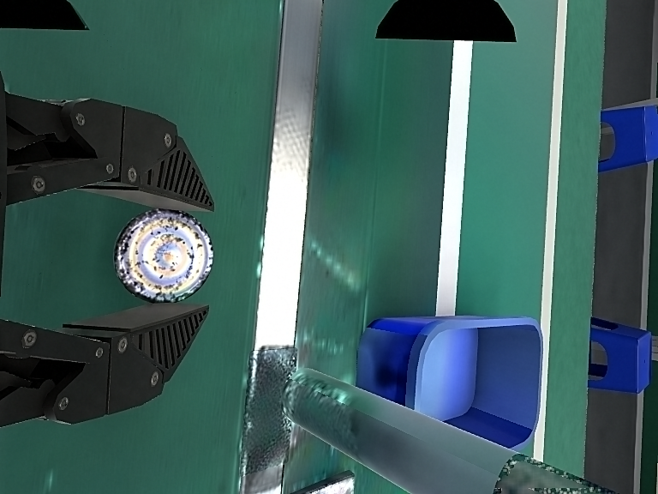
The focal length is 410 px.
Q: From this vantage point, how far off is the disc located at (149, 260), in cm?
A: 19.3 centimeters
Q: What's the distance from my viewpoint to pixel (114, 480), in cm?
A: 24.6 centimeters
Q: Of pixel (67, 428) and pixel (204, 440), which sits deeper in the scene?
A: Pixel (204, 440)
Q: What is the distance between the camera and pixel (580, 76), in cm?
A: 72.0 centimeters
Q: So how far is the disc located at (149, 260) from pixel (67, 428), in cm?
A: 12.1 centimeters
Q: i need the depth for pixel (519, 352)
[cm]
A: 46.2 centimeters
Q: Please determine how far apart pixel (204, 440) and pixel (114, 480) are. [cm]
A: 5.7 centimeters
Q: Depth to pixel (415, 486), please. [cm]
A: 21.8 centimeters
